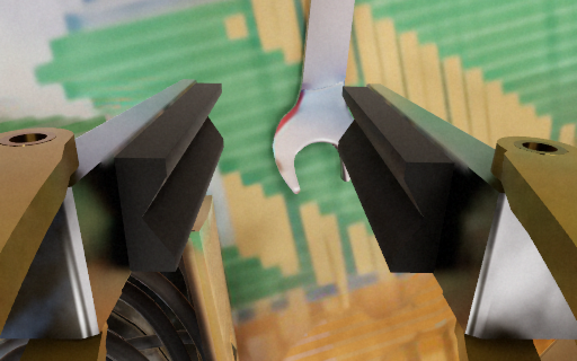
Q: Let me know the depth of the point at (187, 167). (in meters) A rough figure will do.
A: The camera is 0.09 meters from the point at (187, 167).
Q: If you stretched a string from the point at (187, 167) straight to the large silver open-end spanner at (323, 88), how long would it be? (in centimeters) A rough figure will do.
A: It comes to 12 centimeters.
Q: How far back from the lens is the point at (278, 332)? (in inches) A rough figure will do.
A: Maybe 9 inches.
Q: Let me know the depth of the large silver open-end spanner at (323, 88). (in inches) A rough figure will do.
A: Somewhere near 8 inches.
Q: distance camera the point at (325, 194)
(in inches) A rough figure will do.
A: Somewhere near 9 inches.
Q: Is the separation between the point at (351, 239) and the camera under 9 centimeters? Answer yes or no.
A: No
